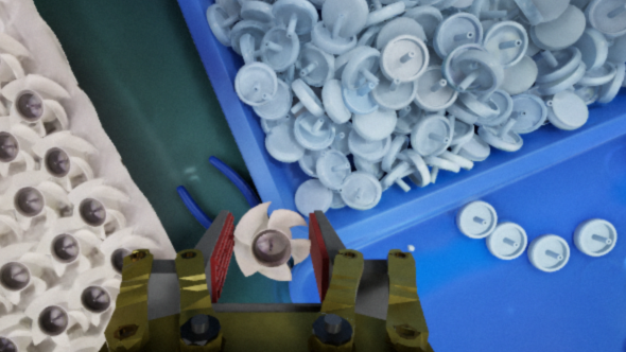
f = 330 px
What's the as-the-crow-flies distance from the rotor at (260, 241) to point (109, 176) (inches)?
5.4 in
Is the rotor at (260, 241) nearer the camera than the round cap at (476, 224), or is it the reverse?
the rotor
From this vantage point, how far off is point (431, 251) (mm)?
295 mm
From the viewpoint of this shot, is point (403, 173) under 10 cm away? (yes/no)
no
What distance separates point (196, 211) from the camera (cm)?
26.4 cm
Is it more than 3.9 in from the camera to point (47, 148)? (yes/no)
yes
